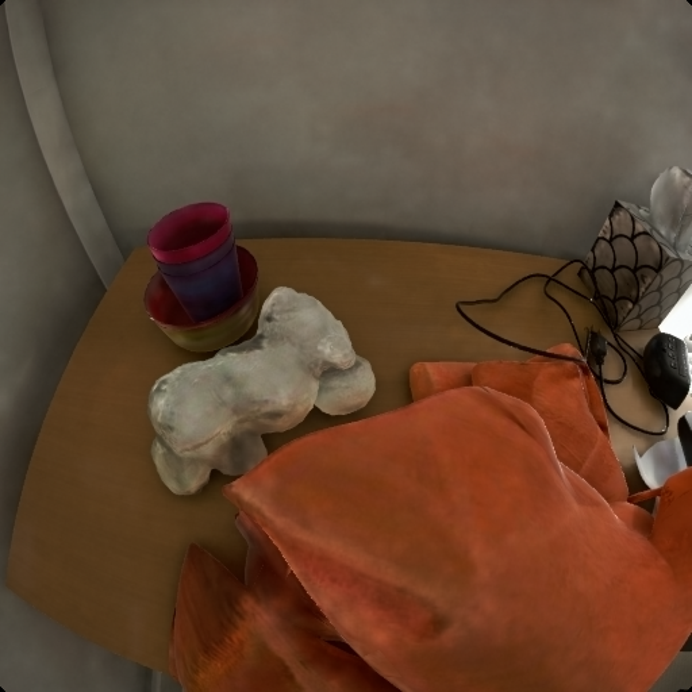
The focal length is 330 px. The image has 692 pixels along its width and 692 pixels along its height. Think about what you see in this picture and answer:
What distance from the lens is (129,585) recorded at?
0.175m

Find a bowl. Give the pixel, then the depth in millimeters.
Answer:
(192, 342), 284 millimeters

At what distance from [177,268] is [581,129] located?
0.458 metres

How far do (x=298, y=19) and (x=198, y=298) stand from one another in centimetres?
29.9

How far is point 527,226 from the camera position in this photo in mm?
397

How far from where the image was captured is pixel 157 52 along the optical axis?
22.9cm

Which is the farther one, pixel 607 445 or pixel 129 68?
pixel 129 68

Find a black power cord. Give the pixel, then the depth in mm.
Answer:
(598, 341), 300 mm

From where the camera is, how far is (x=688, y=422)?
0.206 meters

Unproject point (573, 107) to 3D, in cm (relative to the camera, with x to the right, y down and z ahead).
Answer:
(26.0, -27.2, 24.9)

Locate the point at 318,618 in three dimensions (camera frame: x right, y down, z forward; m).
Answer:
(-0.014, 0.136, 0.128)

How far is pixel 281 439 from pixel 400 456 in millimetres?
139

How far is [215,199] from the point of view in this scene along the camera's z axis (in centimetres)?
40.5

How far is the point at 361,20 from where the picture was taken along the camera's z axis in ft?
0.713

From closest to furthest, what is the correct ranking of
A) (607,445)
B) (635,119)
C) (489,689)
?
(489,689) < (607,445) < (635,119)

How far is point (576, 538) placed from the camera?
0.377 feet

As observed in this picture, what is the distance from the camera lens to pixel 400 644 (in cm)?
9.4

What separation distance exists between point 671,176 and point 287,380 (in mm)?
463

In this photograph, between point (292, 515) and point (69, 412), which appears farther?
point (69, 412)

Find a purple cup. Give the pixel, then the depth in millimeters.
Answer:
(196,298), 268 millimeters
